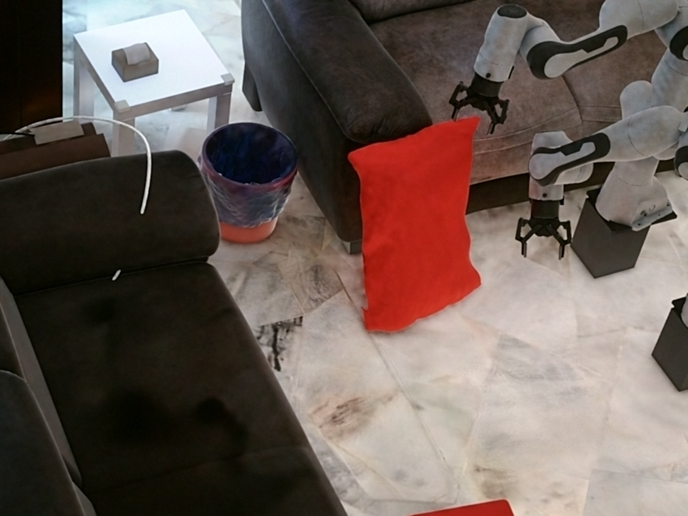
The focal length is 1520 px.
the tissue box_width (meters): 0.12
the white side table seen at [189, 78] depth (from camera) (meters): 4.24
